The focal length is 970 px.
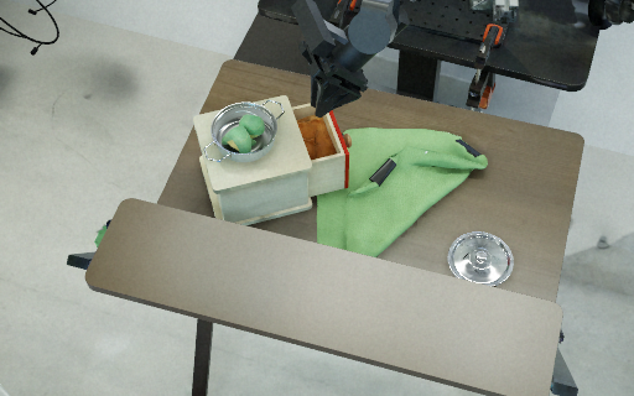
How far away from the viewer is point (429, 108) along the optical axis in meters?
1.625

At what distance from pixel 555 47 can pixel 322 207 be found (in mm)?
522

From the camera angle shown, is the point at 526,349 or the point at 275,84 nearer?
the point at 526,349

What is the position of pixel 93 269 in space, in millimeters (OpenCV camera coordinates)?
(-303, 97, 1311)

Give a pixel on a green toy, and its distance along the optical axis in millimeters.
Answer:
[248, 125], 1426 millimeters

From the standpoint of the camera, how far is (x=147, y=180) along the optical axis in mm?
2430

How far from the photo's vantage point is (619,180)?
7.929 ft

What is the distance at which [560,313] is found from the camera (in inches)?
49.64

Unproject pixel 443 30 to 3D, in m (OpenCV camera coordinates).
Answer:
(0.223, -0.295, 1.699)

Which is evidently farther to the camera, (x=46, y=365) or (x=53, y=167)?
(x=53, y=167)

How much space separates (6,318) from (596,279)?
4.470 ft

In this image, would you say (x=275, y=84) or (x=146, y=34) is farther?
(x=146, y=34)

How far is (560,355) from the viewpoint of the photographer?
145.7 cm

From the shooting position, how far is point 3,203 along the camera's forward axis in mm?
2392

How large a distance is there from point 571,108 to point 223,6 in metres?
1.020

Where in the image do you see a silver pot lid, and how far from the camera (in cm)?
(497,260), 145.3 cm

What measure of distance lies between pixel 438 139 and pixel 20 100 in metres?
1.423

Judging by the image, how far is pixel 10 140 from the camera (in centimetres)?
250.8

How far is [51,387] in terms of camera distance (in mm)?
2106
